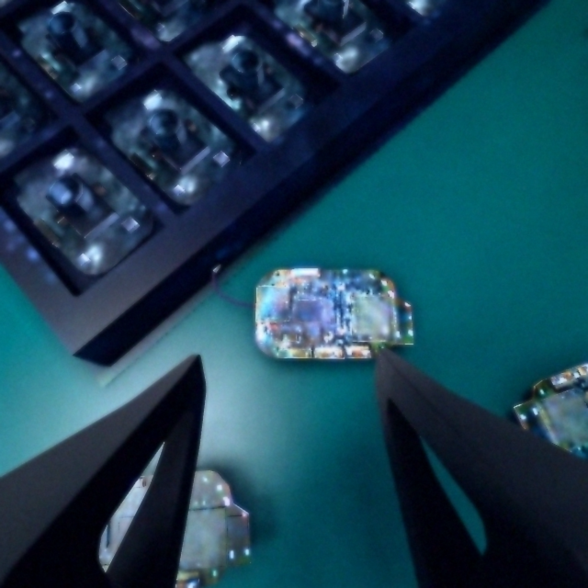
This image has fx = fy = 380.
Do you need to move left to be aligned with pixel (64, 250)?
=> yes
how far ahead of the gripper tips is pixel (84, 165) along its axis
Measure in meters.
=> approximately 0.090 m
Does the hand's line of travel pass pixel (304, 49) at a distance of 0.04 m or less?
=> no
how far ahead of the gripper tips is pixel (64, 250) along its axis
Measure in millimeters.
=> approximately 61 mm
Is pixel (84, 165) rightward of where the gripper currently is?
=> no
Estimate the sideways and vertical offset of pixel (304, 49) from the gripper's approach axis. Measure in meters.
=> 0.010 m right, then 0.088 m up
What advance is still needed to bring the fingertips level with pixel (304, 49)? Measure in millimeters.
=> approximately 126 mm
